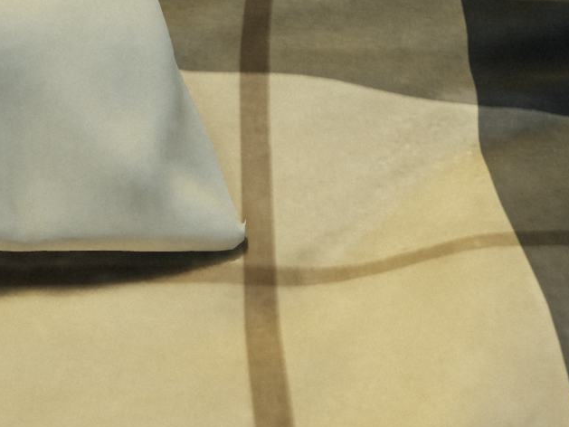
The surface at 271,42 and the surface at 6,342: distance, in mm?
137
Guess how far the surface at 6,342 is from the lens. [mm]
221
How far off is the surface at 37,231 from whoever took this picture, in mm?
225
Can you tell if the surface at 32,186 is closer to the camera than the surface at 271,42?
yep
Which object has the greater depth, the surface at 261,185 or the surface at 157,201?
surface at 261,185
How far is the surface at 261,185 to the surface at 32,186, in mm?
70
What's the range from the camera to the surface at 489,307, in mm?
237
